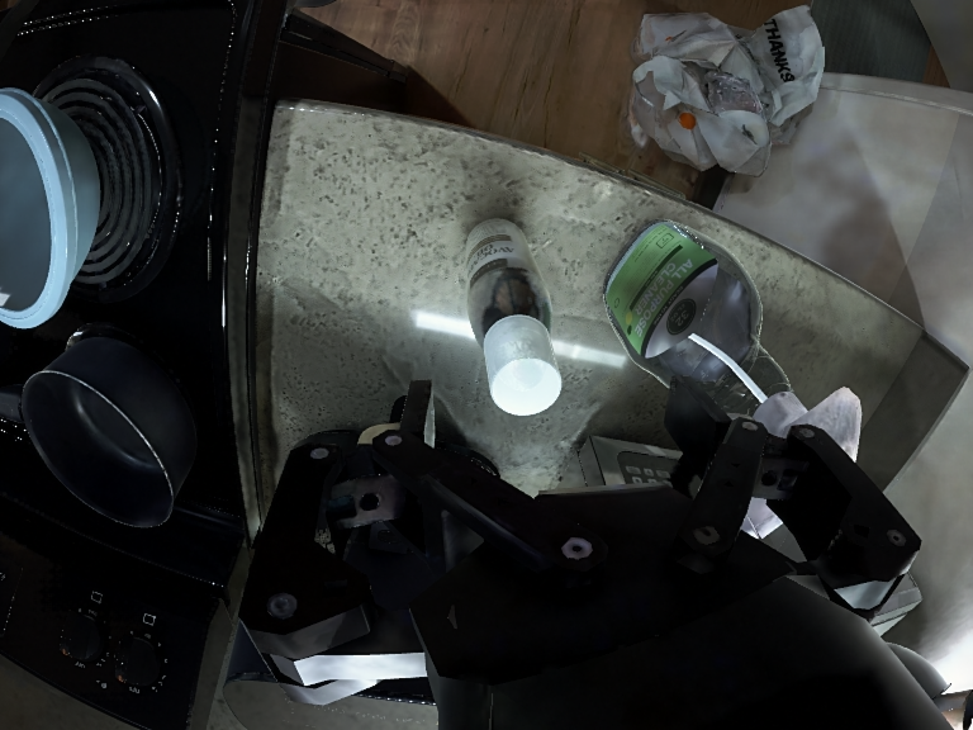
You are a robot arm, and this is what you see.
What distance is the bowl at pixel x=84, y=167 from the robot's fingertips (millimetres)?
337 mm.
How far laterally do the gripper fingers have to travel to be aligned with point x=634, y=294 (millimetres)?
Right by 101 mm.
For a student exercise: find the displacement, in the gripper frame, from the fingertips to point x=227, y=212. [millimetres]
Left by 214 mm, up by 69 mm and forward by 171 mm.
fingertips to the clear spray bottle at pixel x=696, y=289 under 200 mm? (yes/no)
Yes.
from the fingertips, is the slim spray bottle at pixel x=493, y=284 under 200 mm away
(yes/no)
Yes.
